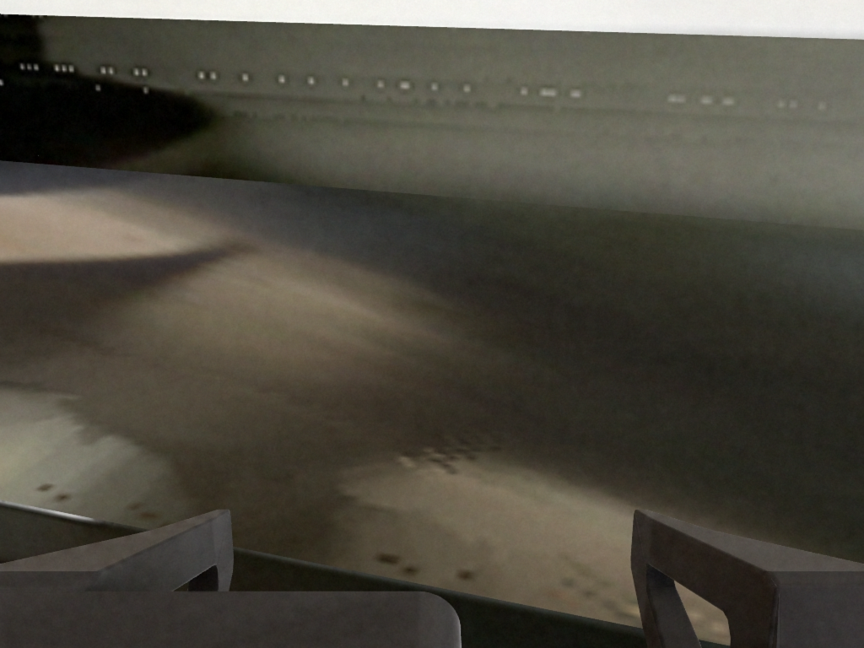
Describe the move, relative to the hand, that would put the fingertips at pixel <585, 597>. [meters] Positive means left and up and forward.
(-0.040, -0.035, 0.029)
how far is the hand from pixel <344, 553> at the finger tips
[meters]
0.063
alignment move for pixel <623, 589>? [meters] Count left and up as positive.
(-0.051, -0.034)
What advance is still needed to bring the fingertips level with pixel <623, 589>? [meters]
0.033
